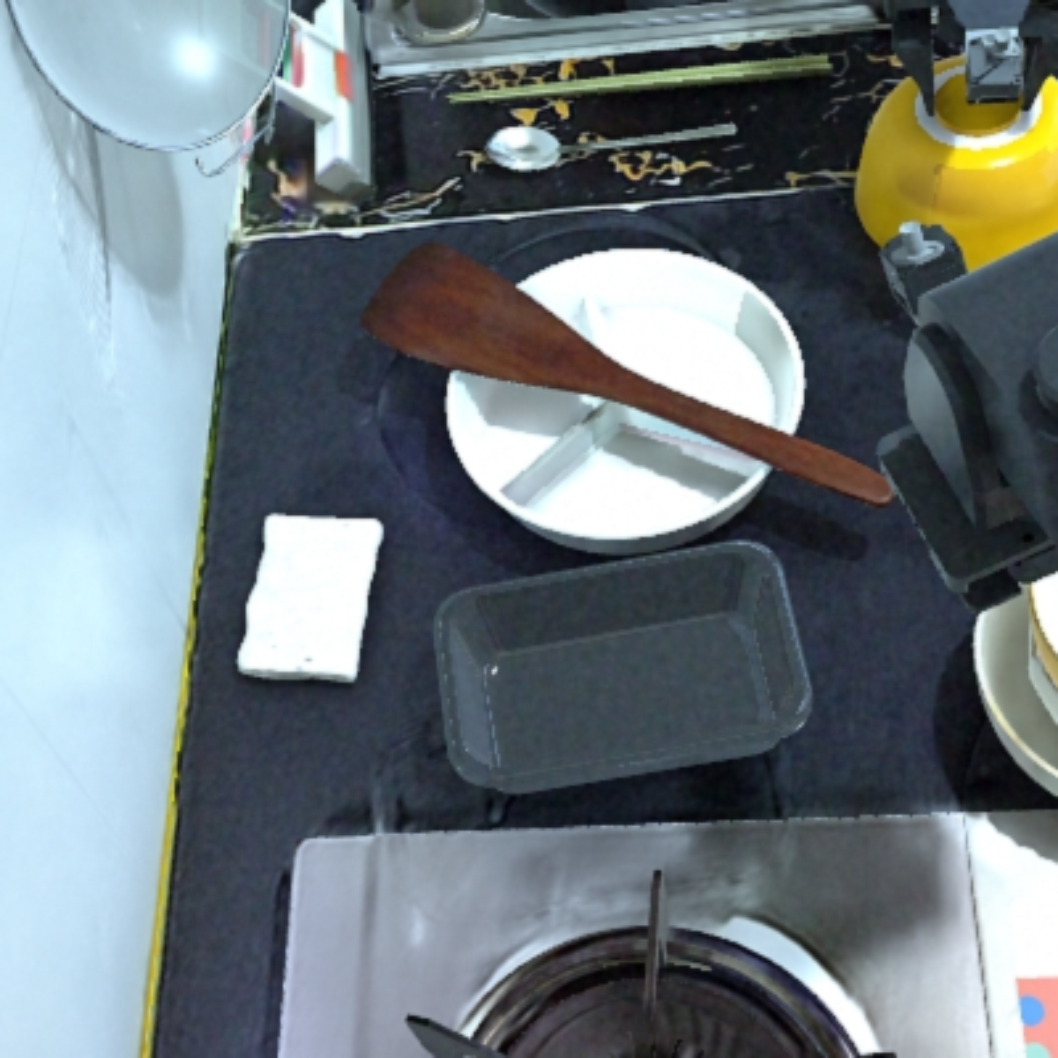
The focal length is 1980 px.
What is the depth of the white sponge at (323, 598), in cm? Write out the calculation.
Real span ~ 6.5 cm
Opposite edges: (254, 586), (367, 607)
Span in pixels = sqrt((367 - 254)**2 + (607 - 586)**2) = 115 px
Depth = focal length * real span / span in pixels = 1980 * 6.5 / 115 = 111.9 cm
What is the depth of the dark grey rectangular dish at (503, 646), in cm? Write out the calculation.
Real span ~ 17.8 cm
Opposite edges: (442, 700), (798, 637)
Span in pixels = sqrt((798 - 442)**2 + (700 - 637)**2) = 362 px
Depth = focal length * real span / span in pixels = 1980 * 17.8 / 362 = 97.4 cm
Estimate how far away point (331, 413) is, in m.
1.159
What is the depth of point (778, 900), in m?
0.945
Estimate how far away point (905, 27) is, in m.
1.048
